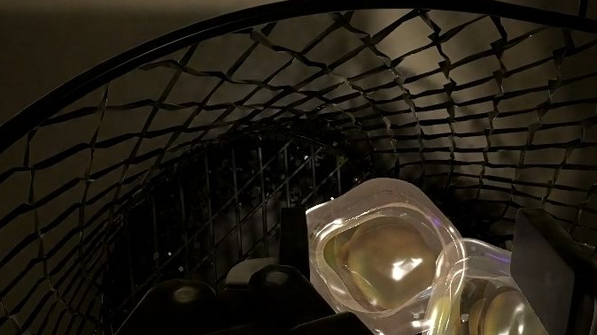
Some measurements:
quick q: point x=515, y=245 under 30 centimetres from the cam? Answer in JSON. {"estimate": true}
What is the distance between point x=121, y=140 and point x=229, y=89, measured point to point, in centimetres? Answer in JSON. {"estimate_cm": 9.0}
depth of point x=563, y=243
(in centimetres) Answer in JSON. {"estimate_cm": 14.2}
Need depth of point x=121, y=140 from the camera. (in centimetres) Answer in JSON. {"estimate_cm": 9.9}
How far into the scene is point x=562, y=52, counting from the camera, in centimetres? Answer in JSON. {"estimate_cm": 9.9}
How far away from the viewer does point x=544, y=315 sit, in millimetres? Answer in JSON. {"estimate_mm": 146}
